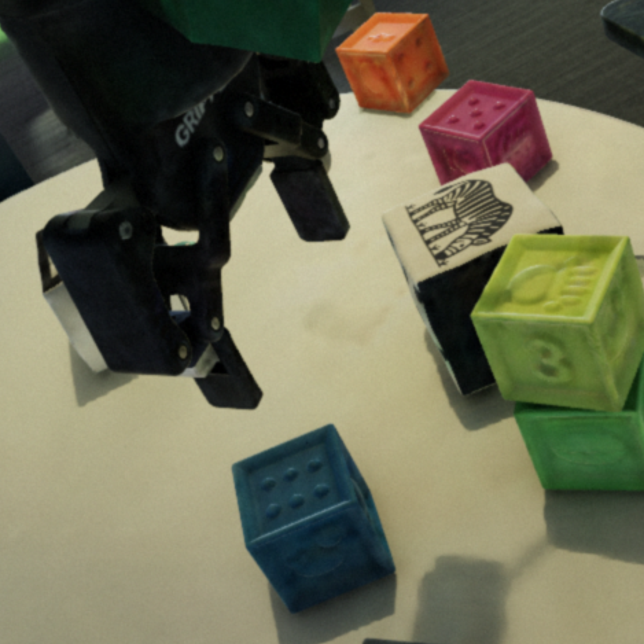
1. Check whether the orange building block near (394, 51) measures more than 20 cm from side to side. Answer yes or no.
No.
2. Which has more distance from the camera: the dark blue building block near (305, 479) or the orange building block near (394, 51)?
The orange building block.
